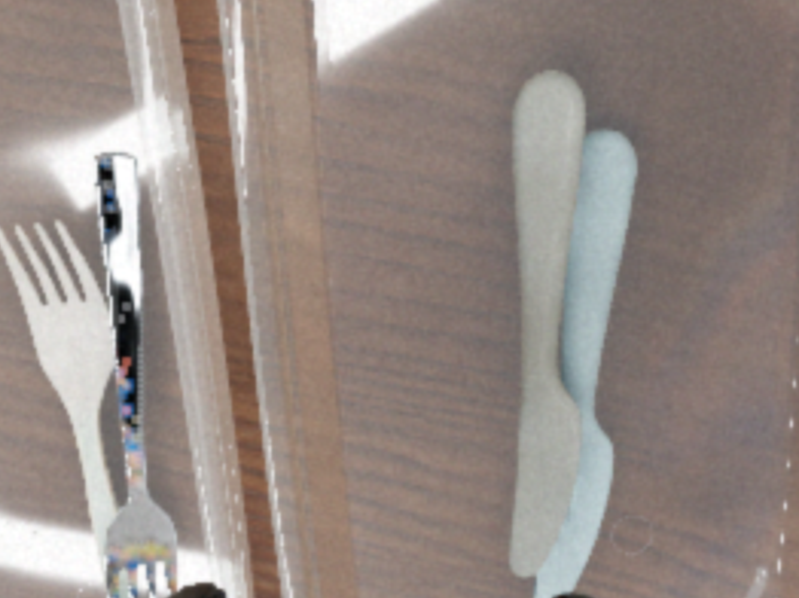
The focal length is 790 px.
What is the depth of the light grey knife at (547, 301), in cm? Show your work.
Physical size ≈ 16.3 cm
Edges: (545, 560), (549, 70)
Size in the image = sqrt((549 - 545)^2 + (560 - 70)^2) = 490 px
Depth = focal length * physical size / size in the image = 790 * 16.3 / 490 = 26.3 cm
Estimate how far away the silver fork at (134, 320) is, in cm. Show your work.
Physical size ≈ 14.0 cm
Edges: (130, 152), (140, 564)
Size in the image = sqrt((140 - 130)^2 + (564 - 152)^2) = 412 px
Depth = focal length * physical size / size in the image = 790 * 14.0 / 412 = 26.8 cm
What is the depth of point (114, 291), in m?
0.25
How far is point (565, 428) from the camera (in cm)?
25.8
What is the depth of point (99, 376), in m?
0.26
